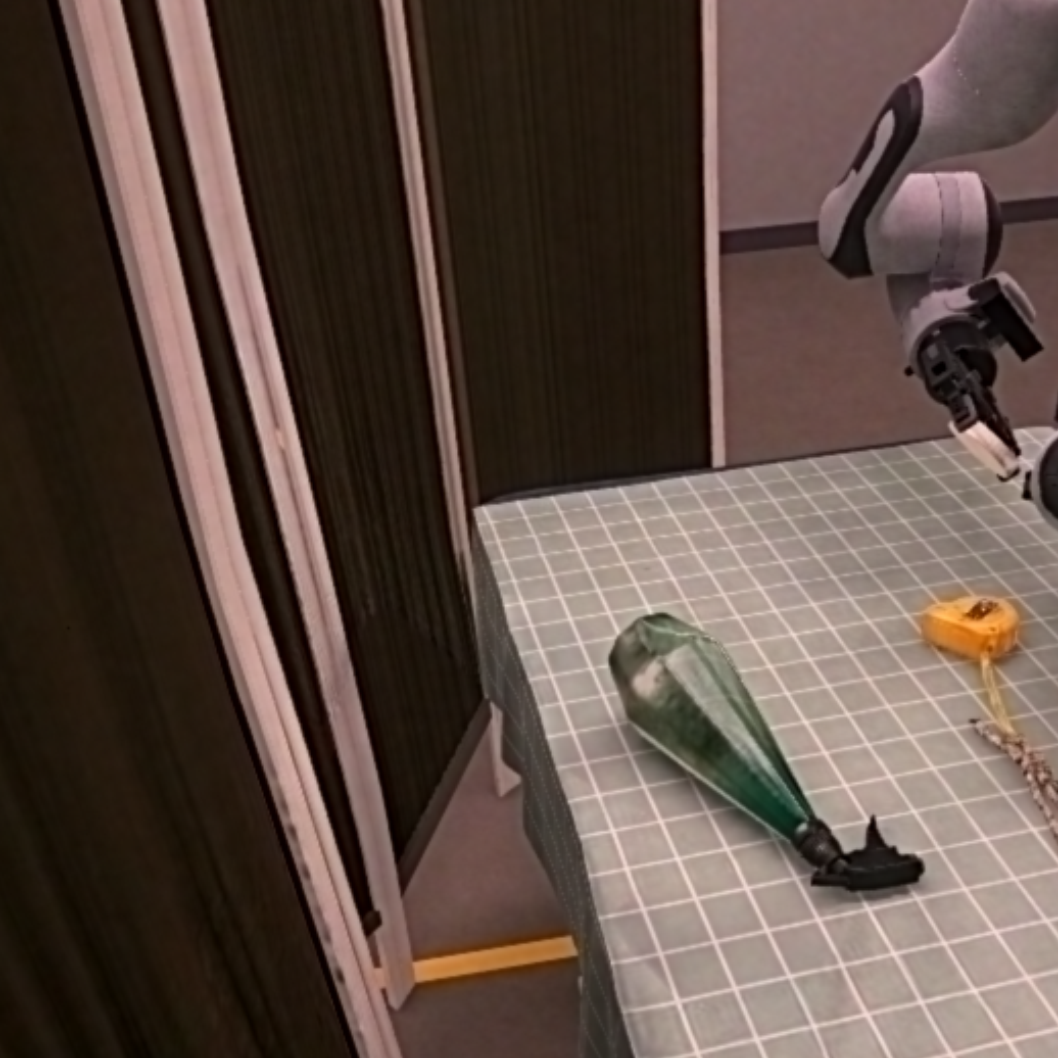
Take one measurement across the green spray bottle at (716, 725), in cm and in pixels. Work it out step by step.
Actual size ≈ 7.9 cm
Edges: (674, 758), (754, 698)
Apparent size = √((754 − 674)² + (758 − 698)²) = 100 px
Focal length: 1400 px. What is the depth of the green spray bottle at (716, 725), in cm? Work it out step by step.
Distance = focal length × actual size ÷ apparent size = 1400 × 7.9 ÷ 100 = 110.6 cm
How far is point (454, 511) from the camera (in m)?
2.060
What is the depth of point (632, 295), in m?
2.098
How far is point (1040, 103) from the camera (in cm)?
118.1
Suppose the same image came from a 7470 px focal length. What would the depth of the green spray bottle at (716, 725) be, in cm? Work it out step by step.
Distance = focal length × actual size ÷ apparent size = 7470 × 7.9 ÷ 100 = 590.1 cm
